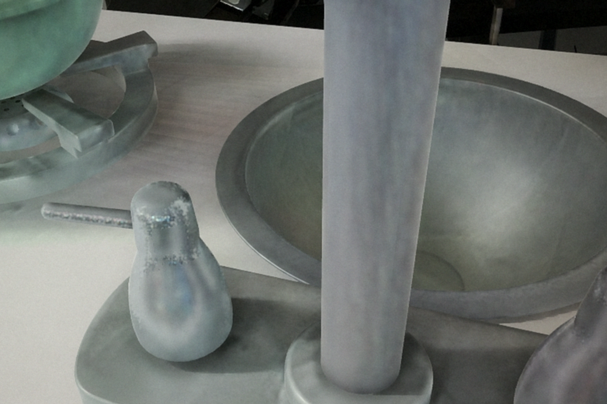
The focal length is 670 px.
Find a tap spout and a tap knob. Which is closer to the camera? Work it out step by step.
Tap spout: pixel (365, 184), depth ≈ 12.0 cm
Tap knob: pixel (186, 308), depth ≈ 16.5 cm
Comparison: 12.0 < 16.5
Closer to the camera: tap spout
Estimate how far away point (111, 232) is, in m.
0.248
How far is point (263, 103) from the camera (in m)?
0.306
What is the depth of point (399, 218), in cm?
12.5
